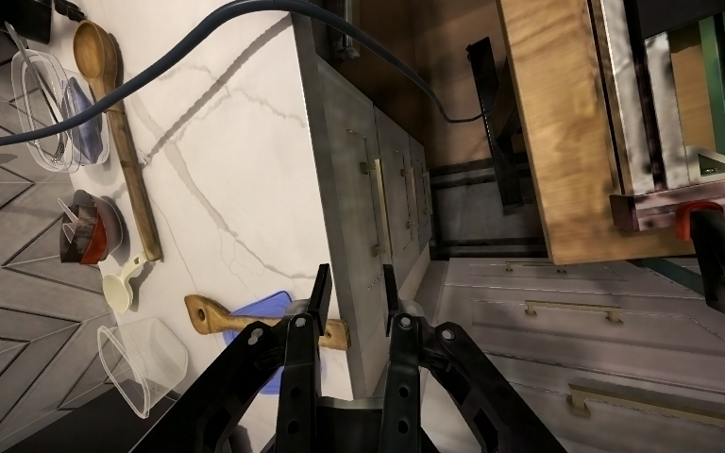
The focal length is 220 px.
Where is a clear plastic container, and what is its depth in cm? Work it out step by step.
Location: (163, 364)
Opposite edges: (118, 325), (168, 392)
Span in the image = √((168 - 118)² + (392 - 325)²) = 84 px
True span ≈ 13.9 cm
Distance from the camera = focal length × true span / span in the image = 220 × 13.9 / 84 = 36.4 cm
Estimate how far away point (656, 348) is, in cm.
35.7
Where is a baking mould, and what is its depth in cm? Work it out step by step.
Location: (90, 247)
Opposite edges: (83, 205), (83, 265)
Span in the image = 265 - 205 = 60 px
True span ≈ 10.7 cm
Distance from the camera = focal length × true span / span in the image = 220 × 10.7 / 60 = 39.2 cm
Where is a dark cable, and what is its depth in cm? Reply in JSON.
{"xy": [168, 58], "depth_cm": 19.8}
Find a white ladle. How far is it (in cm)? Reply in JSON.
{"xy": [119, 296], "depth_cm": 44.4}
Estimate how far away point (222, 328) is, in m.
0.294
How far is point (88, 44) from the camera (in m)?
0.308
